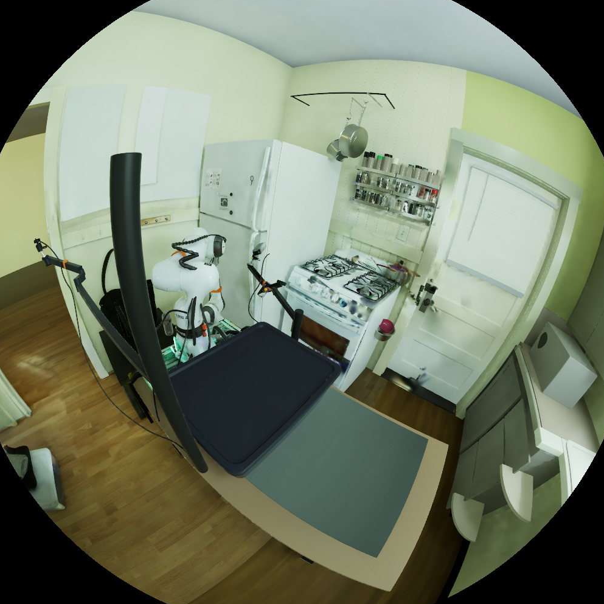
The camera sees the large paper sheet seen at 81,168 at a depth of 70.3 cm.
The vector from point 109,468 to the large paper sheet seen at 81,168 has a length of 179.9 cm.
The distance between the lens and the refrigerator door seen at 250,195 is 118.6 cm.
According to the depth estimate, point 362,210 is 164.8 cm from the camera.
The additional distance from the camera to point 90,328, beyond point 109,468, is 36.8 cm.
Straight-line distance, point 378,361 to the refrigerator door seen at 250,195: 171.1 cm.
